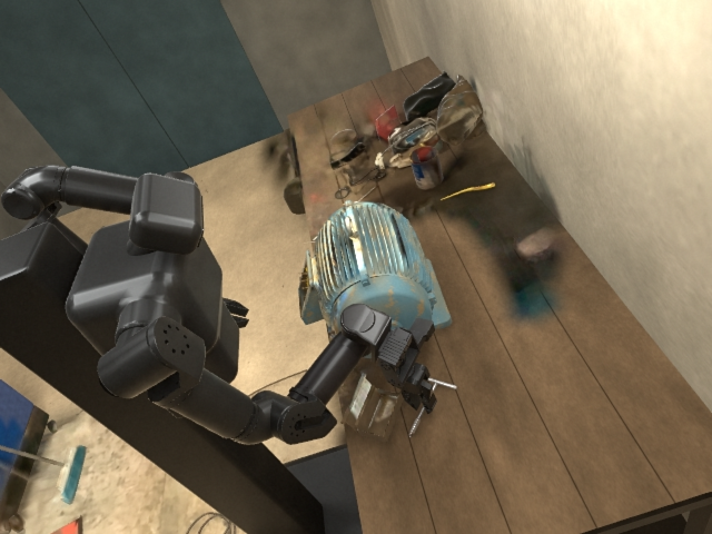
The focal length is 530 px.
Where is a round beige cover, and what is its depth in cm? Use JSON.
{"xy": [343, 140], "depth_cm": 229.6}
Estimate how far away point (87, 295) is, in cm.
91.3
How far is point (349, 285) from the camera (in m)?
1.313
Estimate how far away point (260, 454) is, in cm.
154.7
